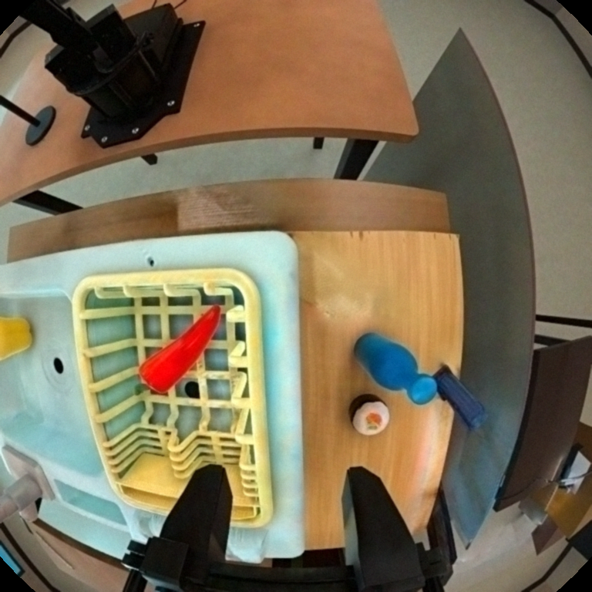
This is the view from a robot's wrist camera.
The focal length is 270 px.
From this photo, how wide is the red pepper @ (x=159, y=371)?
2 cm
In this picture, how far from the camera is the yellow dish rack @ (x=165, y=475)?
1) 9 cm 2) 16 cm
2
